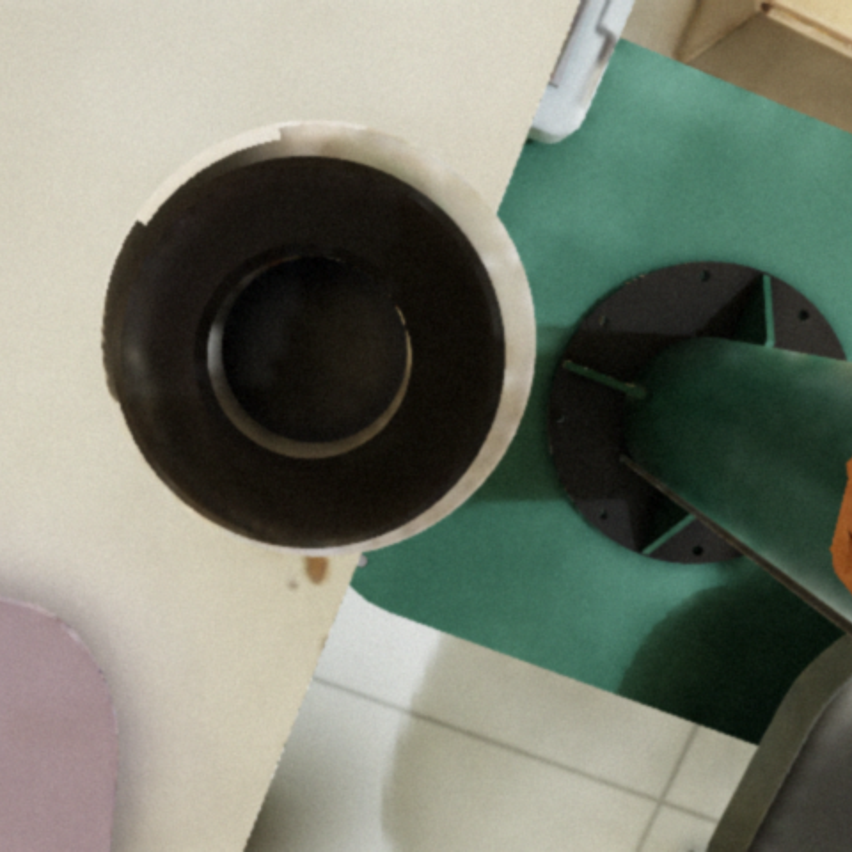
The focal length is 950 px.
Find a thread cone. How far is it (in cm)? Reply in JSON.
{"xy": [387, 378], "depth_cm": 9.0}
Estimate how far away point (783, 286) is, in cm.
76.2
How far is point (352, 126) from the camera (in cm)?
9.2
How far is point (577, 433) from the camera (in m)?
0.779
